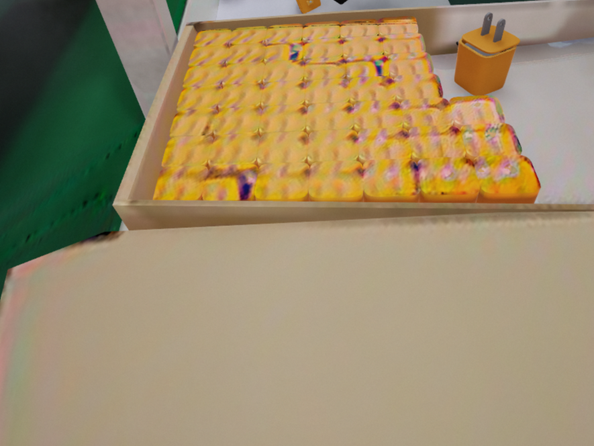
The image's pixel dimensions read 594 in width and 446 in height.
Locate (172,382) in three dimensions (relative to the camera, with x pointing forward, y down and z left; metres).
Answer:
(0.182, 0.064, 0.050)

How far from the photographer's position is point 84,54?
1.792 ft

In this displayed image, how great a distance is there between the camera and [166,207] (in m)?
0.235

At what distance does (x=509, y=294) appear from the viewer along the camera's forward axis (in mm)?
192

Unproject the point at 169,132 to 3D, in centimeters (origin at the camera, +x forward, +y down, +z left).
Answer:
(30.8, -6.0, 8.6)

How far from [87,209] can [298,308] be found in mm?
245

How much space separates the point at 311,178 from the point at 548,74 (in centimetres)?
23.5

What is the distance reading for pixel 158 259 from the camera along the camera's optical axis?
22.1 centimetres

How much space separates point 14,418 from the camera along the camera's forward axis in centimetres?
17.9

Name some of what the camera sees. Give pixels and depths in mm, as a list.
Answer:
- packed closed adapter (290, 140): 290 mm
- orange plug (497, 43): 336 mm

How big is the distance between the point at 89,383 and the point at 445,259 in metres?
0.159

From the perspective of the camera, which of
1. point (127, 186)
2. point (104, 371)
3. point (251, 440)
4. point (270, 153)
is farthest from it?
point (270, 153)

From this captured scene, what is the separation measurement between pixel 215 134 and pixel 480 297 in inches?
7.59

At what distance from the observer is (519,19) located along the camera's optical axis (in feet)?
1.252

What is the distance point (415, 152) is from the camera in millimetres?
271

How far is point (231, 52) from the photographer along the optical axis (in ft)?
1.223

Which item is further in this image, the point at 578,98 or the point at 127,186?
the point at 578,98

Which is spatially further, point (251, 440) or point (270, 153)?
point (270, 153)
